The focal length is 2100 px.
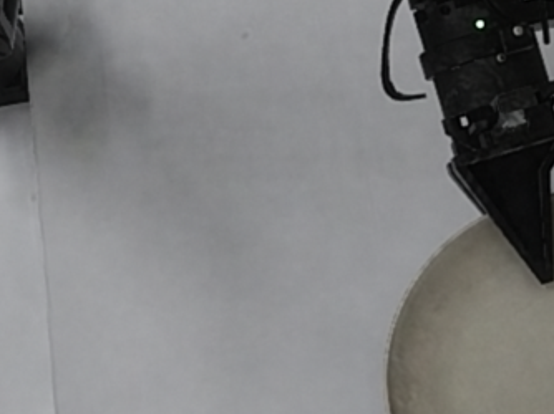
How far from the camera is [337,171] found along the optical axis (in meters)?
1.284

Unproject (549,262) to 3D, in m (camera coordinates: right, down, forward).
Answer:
(0.141, 0.029, 1.092)

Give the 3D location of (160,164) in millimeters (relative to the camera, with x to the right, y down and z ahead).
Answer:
(-73, -26, 1306)

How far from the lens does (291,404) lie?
124.5 cm

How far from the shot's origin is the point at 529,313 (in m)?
1.095

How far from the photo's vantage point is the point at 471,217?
4.134 ft

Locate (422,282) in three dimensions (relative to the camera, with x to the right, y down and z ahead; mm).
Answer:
(75, 39, 1094)

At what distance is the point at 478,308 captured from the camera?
1100mm

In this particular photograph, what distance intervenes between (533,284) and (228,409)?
23.6cm

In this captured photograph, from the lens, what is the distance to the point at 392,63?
1.299 m

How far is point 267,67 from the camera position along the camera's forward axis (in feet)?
4.308

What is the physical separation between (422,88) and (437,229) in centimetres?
9.1

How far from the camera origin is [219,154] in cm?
130.1

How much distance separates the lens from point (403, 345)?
108.8cm

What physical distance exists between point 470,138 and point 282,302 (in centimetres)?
21.1
